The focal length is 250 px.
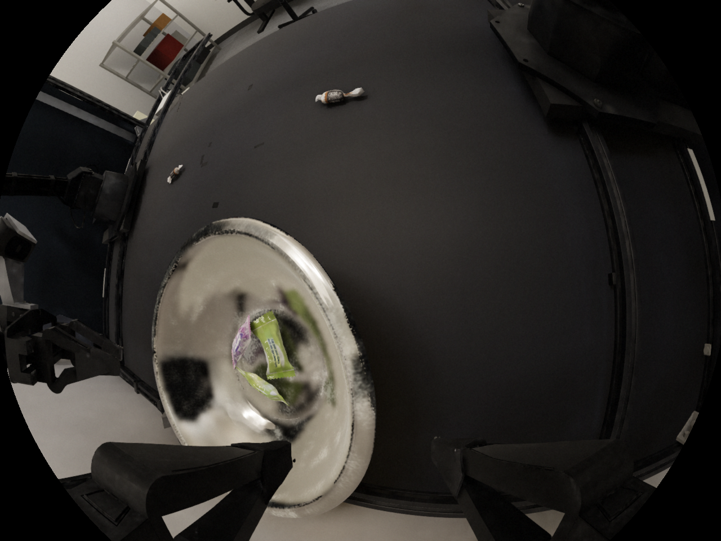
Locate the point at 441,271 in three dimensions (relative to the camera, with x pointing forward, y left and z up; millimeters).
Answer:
(190, -63, -1)

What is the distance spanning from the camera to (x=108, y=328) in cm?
46.1

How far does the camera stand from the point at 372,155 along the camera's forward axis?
224 mm

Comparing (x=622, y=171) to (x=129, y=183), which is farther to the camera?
(x=129, y=183)

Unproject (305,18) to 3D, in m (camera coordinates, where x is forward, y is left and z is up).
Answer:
(0.326, 0.114, 0.515)

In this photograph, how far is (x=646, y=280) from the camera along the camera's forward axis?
118mm

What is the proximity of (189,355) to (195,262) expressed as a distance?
0.112m

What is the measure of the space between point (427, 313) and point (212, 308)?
0.216m

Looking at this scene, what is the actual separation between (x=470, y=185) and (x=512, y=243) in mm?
59

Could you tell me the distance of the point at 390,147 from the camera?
219 millimetres

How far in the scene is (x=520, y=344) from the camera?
160 mm

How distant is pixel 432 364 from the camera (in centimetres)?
18.2

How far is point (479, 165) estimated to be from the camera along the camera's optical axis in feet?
0.616

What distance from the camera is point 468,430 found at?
16.3 cm

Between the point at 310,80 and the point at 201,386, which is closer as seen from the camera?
the point at 201,386

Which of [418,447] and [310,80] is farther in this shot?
[310,80]

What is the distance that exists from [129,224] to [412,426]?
0.678m

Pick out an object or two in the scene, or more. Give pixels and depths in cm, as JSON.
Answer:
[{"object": "green candy", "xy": [270, 329], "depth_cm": 22.2}]
